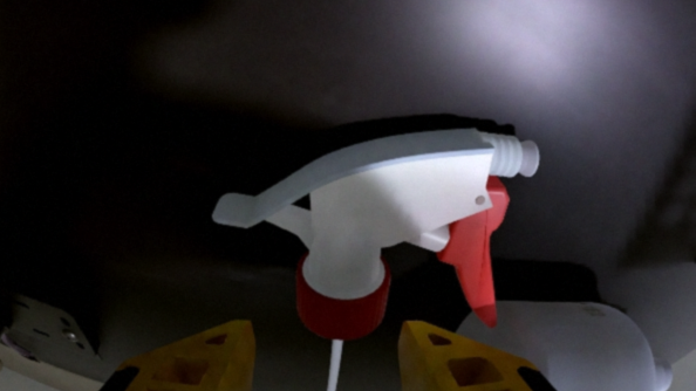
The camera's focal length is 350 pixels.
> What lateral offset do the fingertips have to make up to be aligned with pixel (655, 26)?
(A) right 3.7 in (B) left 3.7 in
(A) right 3.7 in
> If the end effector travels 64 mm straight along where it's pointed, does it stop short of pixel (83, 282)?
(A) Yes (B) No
(B) No
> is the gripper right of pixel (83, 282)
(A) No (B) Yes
(B) Yes
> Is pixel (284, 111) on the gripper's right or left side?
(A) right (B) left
(B) left
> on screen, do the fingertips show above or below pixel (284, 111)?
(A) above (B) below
(B) below
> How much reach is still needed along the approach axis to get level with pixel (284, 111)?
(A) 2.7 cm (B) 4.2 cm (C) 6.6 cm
(A) 2.7 cm
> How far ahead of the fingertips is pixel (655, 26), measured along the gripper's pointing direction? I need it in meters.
0.018 m
